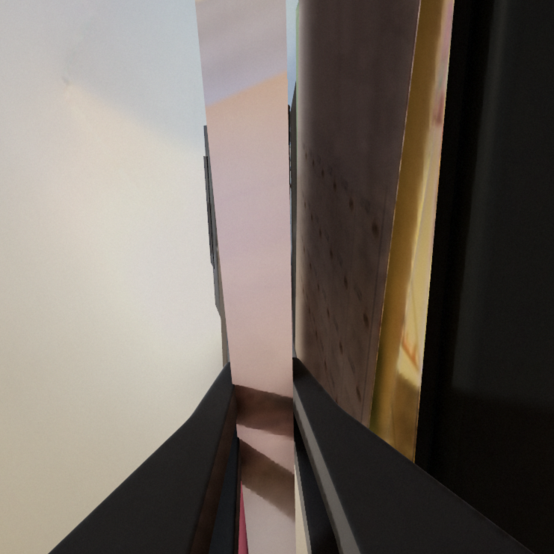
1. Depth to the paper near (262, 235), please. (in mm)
79
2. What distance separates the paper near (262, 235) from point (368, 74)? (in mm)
75
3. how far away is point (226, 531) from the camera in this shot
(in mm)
88
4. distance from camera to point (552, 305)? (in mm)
115
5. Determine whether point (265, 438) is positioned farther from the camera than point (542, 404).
no
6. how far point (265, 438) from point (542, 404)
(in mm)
88
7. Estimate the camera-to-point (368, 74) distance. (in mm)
122
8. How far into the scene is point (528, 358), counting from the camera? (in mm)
119
